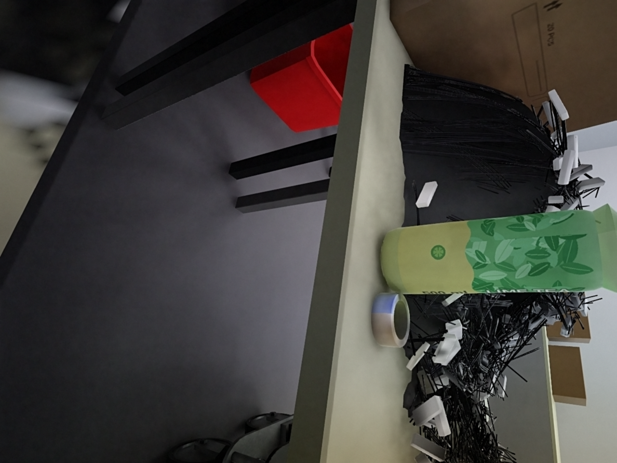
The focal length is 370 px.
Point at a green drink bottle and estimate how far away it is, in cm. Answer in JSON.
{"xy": [465, 264], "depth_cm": 29.1}
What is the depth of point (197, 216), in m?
1.10
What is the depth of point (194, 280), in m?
1.07
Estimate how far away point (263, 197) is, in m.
1.18
